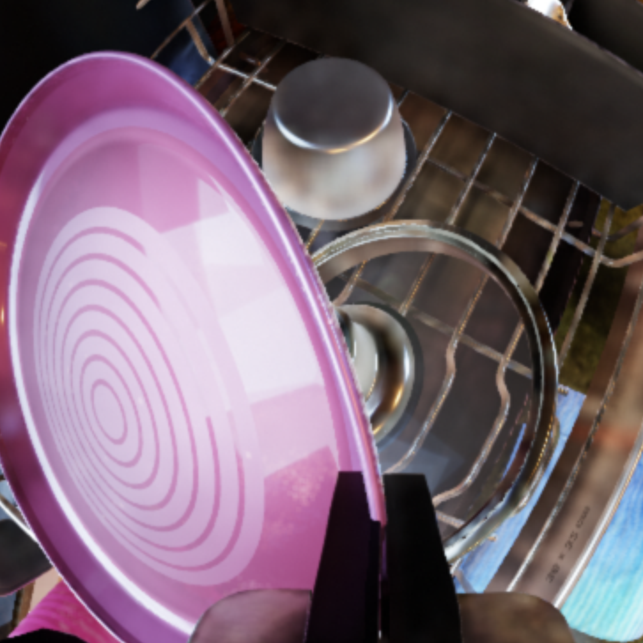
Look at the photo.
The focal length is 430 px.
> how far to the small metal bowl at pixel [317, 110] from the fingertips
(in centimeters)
16.9cm
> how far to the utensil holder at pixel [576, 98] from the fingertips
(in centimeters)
19.8cm
